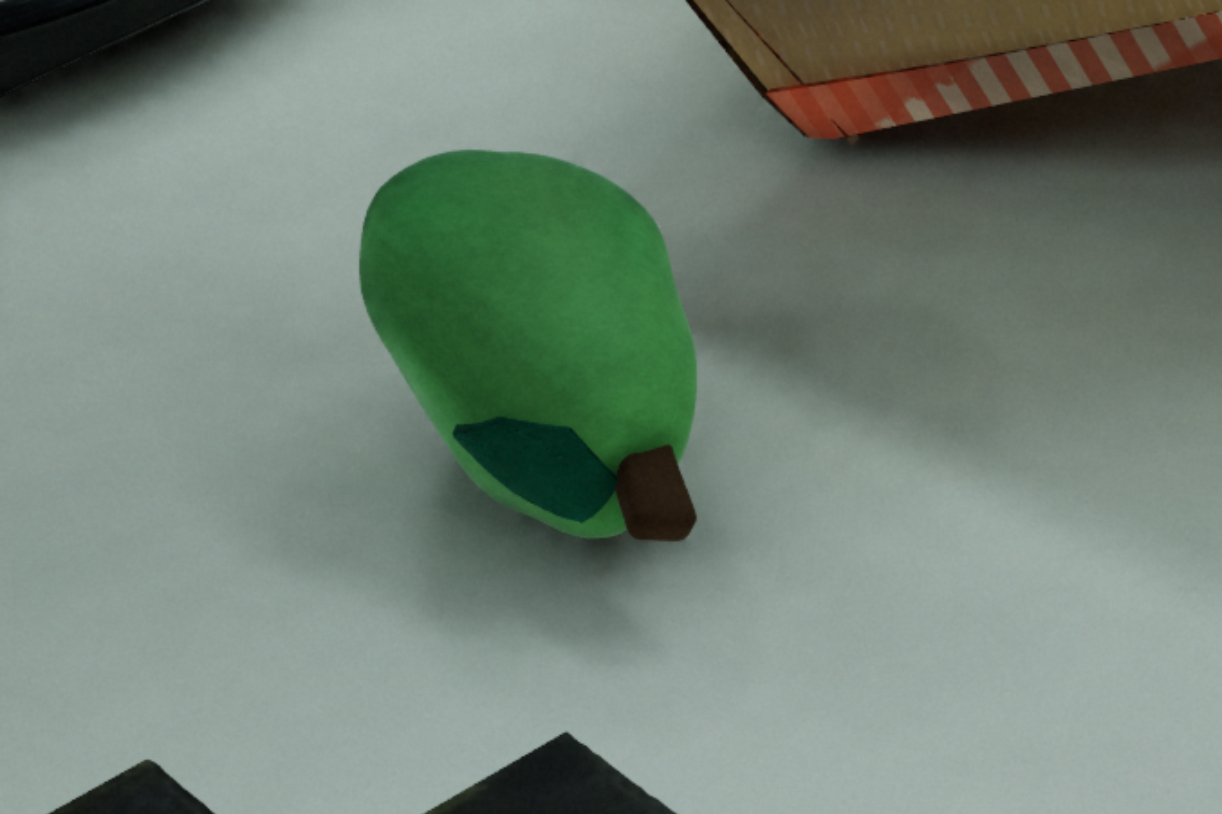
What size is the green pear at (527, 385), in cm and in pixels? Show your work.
True span ≈ 7.1 cm
Edges: (527, 153), (527, 515)
Span in the image = 515 - 153 = 362 px
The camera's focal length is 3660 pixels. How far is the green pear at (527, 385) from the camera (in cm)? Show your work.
Depth = focal length · true span / span in the image = 3660 · 7.1 / 362 = 71.8 cm
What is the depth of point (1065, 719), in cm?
65.0
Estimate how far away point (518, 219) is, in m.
0.693
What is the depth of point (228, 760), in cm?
66.9
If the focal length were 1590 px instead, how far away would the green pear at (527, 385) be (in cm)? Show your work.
Depth = focal length · true span / span in the image = 1590 · 7.1 / 362 = 31.2 cm
